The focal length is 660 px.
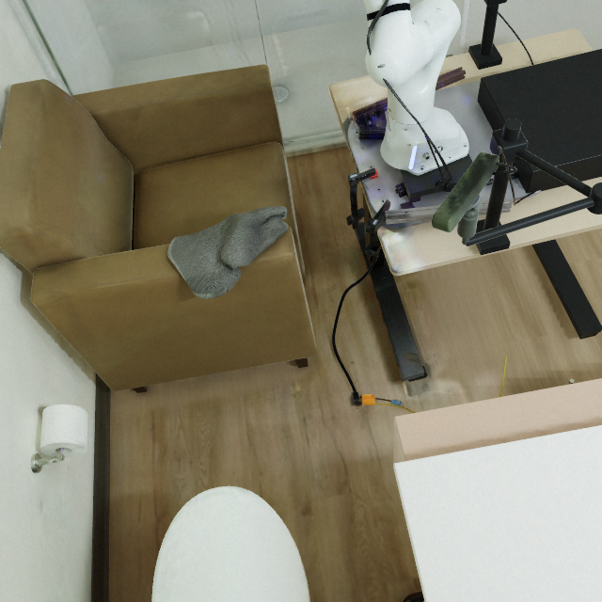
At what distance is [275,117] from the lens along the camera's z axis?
2.159 meters

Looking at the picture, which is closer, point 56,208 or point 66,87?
point 56,208

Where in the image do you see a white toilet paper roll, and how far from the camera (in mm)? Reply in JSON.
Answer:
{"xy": [71, 425], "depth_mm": 1686}

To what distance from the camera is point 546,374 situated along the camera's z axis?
2.191 meters

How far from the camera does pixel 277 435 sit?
2.179 metres

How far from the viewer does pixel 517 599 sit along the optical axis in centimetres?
107.0

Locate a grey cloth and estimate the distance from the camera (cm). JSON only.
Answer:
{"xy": [255, 231], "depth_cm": 171.3}

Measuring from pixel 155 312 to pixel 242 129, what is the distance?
731 mm

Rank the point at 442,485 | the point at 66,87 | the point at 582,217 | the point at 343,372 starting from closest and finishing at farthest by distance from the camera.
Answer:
1. the point at 442,485
2. the point at 582,217
3. the point at 343,372
4. the point at 66,87

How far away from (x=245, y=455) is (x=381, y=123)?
44.37 inches

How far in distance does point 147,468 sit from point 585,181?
1.576 metres

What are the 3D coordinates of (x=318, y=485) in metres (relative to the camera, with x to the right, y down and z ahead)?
(0.055, 0.583, 2.076)

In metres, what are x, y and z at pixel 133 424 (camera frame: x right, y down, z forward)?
(-0.576, 0.424, 2.258)

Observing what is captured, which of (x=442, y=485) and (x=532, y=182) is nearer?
(x=442, y=485)

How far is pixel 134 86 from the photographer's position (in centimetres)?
209.0

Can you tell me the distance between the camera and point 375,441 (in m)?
2.132

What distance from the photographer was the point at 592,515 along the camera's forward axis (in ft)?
3.694

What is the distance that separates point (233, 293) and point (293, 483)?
2.241 ft

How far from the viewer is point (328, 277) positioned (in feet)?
8.177
